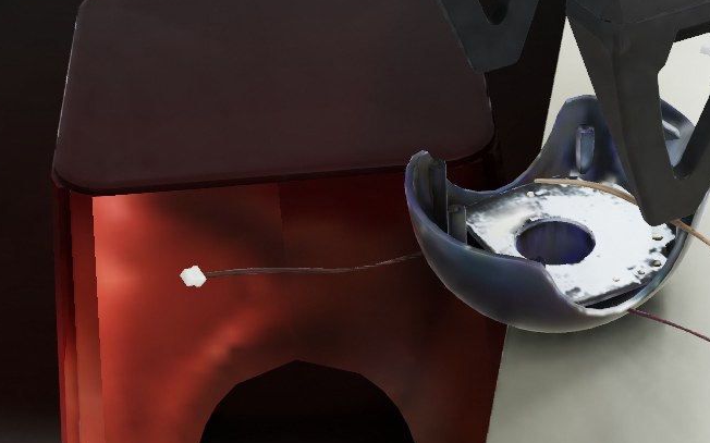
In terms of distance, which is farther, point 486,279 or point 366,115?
point 366,115

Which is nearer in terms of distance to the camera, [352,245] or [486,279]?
[486,279]

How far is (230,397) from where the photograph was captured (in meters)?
1.61

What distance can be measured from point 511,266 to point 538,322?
0.03 metres

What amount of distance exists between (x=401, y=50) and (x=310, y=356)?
0.741ft

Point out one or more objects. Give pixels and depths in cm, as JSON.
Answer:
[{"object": "dark housing", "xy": [599, 248], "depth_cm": 47.4}]

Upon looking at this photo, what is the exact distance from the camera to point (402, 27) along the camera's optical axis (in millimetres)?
1179

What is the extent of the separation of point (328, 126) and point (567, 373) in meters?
0.63

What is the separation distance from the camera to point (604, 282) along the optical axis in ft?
1.51

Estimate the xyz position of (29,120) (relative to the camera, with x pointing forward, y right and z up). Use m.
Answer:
(2.066, -0.402, 0.125)

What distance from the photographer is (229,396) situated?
161.0 cm

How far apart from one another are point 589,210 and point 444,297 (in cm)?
58.8

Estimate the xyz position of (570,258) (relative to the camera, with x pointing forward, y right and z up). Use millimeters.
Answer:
(491, 64, -11)

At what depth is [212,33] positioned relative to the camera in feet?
3.90

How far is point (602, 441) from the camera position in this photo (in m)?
0.44

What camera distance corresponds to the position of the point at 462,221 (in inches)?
18.83

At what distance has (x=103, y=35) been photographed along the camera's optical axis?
1.19 m
